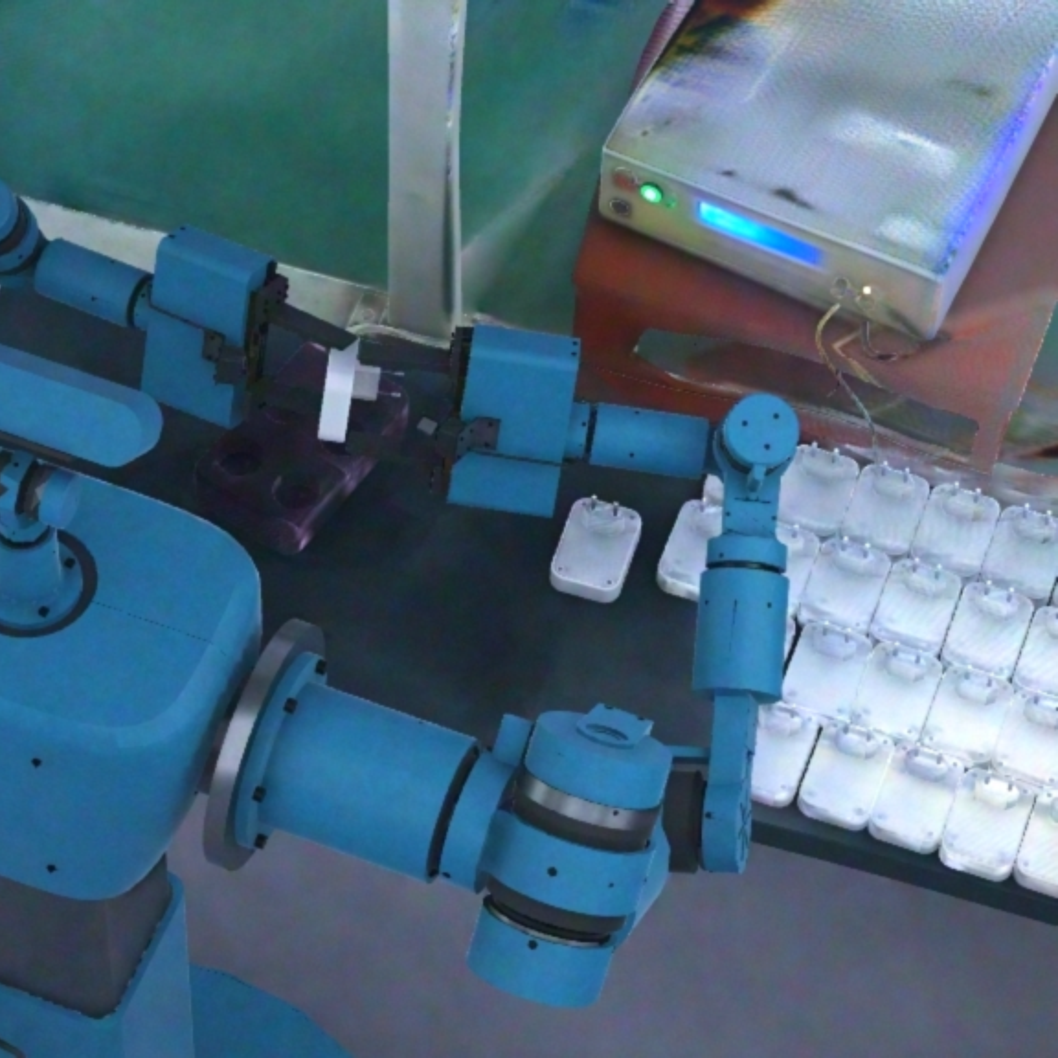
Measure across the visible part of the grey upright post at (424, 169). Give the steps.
Actual size ≈ 5.9 cm
Edges: (389, 169), (459, 169)
Size in pixels = 459 − 389 = 70 px
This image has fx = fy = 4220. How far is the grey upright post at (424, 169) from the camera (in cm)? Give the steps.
Depth = focal length × actual size ÷ size in pixels = 4220 × 5.9 ÷ 70 = 355.7 cm
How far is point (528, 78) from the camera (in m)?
3.807
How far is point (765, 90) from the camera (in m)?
3.505
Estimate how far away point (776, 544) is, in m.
3.191
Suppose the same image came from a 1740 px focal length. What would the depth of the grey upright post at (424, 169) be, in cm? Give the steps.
Depth = focal length × actual size ÷ size in pixels = 1740 × 5.9 ÷ 70 = 146.7 cm
